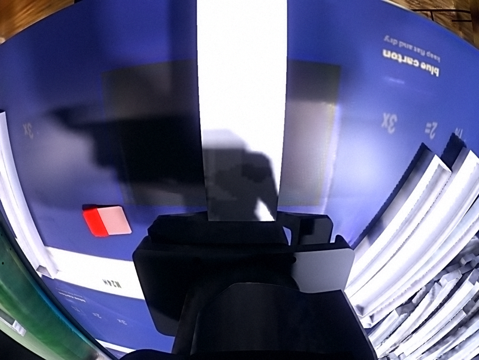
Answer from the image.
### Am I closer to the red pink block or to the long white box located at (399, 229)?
The red pink block.

